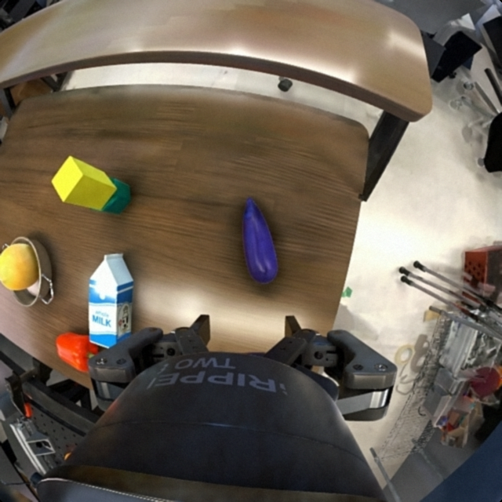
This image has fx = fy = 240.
Query: Lateral shift needed to align the end effector with the teal green block at (121,202) in metres?
Result: 0.142 left
Query: Lateral shift needed to align the end effector with the purple eggplant in metres?
Result: 0.008 right
Query: Lateral shift needed to align the end effector with the milk carton at (114,299) in metres?
Result: 0.142 left
Query: Lateral shift needed to align the end effector with the metal pot at (28,296) in metres?
Result: 0.338 left
Query: Lateral shift needed to align the end effector with pixel (224,297) in metres?
Result: 0.026 left
Query: Lateral shift needed to align the end effector with pixel (143,271) in metres?
Result: 0.123 left
Query: Before grasping pixel (11,248), does the gripper need to go left?
Result: Yes
